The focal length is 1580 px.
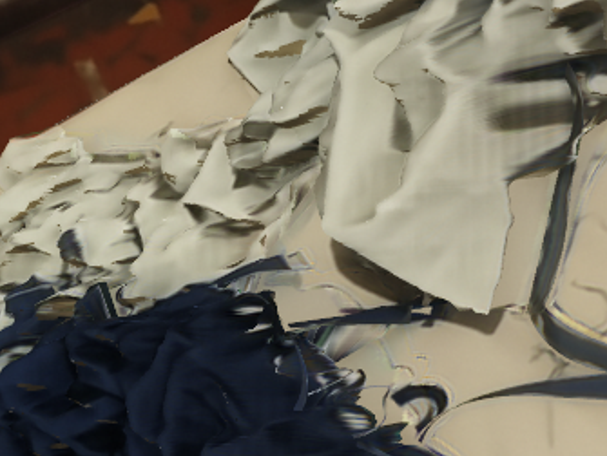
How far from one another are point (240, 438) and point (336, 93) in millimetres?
229

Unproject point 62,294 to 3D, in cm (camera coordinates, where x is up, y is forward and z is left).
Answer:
(-3.7, 90.0, 13.5)

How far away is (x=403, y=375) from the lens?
908mm

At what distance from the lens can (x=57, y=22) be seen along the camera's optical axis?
220.8cm

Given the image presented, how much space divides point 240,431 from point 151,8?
57.21 inches

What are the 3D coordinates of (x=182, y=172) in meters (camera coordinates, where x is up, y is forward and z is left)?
(0.034, 0.978, 0.074)

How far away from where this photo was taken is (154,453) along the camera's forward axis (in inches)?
31.97

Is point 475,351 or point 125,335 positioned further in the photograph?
point 475,351

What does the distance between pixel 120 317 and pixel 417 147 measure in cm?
19.1

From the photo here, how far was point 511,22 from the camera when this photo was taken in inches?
36.56

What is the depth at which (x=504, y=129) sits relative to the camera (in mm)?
913

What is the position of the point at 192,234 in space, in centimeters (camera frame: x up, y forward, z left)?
(-0.4, 93.9, 6.5)

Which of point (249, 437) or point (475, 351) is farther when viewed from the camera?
point (475, 351)

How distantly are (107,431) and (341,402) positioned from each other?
0.410 feet

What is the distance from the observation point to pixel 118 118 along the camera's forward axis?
104.6 cm

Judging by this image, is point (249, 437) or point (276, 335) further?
point (276, 335)

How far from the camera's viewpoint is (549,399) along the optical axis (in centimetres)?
88.7

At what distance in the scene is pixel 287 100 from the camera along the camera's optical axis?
3.146 feet

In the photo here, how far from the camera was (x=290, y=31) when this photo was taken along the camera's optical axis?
1.029 m

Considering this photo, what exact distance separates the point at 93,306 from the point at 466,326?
0.216 metres

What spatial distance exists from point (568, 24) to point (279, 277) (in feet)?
0.759
